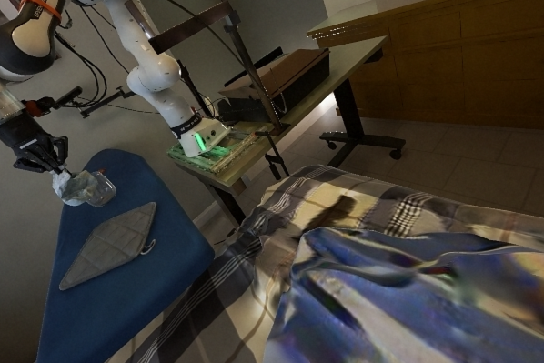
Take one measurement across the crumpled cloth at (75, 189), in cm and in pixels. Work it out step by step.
True size: about 8.7 cm
Edges: (75, 172), (75, 205)
Apparent size = 205 - 172 = 33 px
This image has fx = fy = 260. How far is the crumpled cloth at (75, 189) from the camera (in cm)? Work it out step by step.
Distance from the camera = focal length * true size / apparent size = 260 * 8.7 / 33 = 68.5 cm
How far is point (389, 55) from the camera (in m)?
1.829
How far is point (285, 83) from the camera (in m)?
1.008
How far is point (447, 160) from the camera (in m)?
1.562
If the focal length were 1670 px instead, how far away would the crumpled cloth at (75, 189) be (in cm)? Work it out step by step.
Distance from the camera = focal length * true size / apparent size = 1670 * 8.7 / 33 = 440.3 cm
